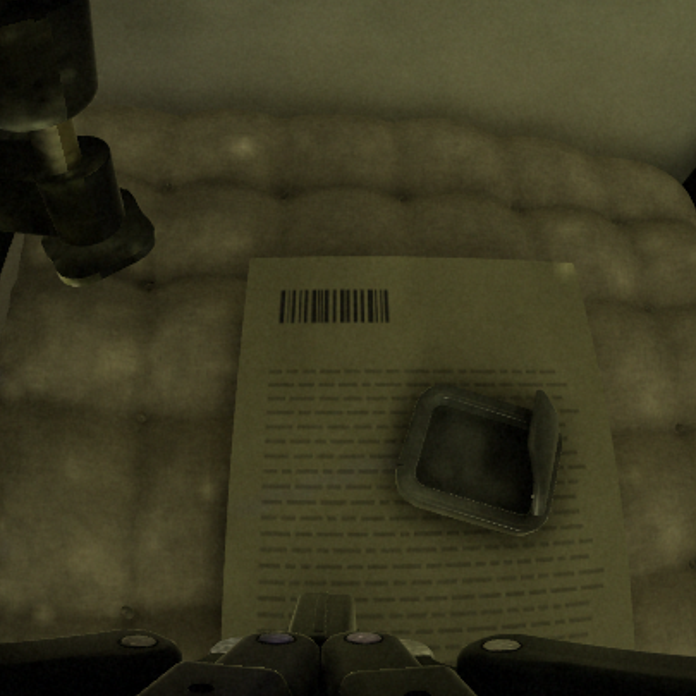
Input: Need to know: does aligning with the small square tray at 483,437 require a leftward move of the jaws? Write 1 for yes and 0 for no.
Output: 0
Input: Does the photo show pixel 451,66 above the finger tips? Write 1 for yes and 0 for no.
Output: 1
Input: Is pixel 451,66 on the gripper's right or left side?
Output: right
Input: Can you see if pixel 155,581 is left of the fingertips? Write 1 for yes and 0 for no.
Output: 1
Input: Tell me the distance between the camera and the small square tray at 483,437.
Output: 18.2 centimeters
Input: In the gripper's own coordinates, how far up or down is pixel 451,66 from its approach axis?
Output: up by 26.8 centimeters
